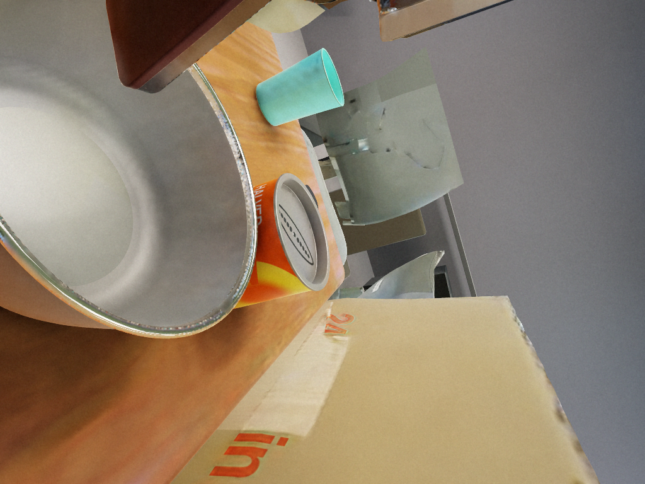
**Question:** How much farther off is the teal cup at (280, 100) than the spot at (114, 475) in inches? Digits only.
**Answer:** 7.7

**Question:** How much farther off is the spot at (84, 46) than the spot at (21, 462) in inches? Digits only.
**Answer:** 1.2

**Question:** How much farther off is the spot at (261, 453) than the spot at (208, 25) in inches? Digits only.
**Answer:** 5.8

**Question:** How far away from the viewer does the spot at (240, 341) sit in inches? Digits only.
**Answer:** 9.1

